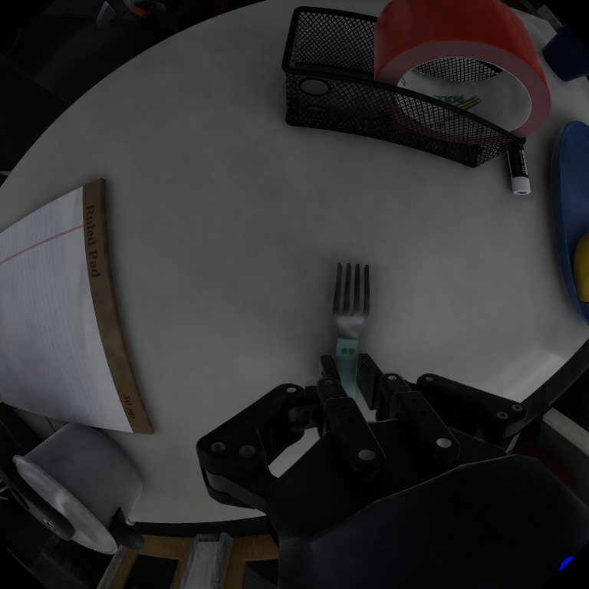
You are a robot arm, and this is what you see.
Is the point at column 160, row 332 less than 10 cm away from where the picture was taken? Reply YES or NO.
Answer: NO.
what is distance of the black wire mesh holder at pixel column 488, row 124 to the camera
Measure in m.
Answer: 0.097 m.
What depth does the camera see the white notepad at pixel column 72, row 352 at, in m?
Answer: 0.173 m.
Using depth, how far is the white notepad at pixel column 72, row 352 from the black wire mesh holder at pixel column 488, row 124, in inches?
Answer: 13.6 in.
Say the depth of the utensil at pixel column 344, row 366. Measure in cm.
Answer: 16.0 cm.
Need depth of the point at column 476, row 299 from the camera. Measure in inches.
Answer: 6.8 in.
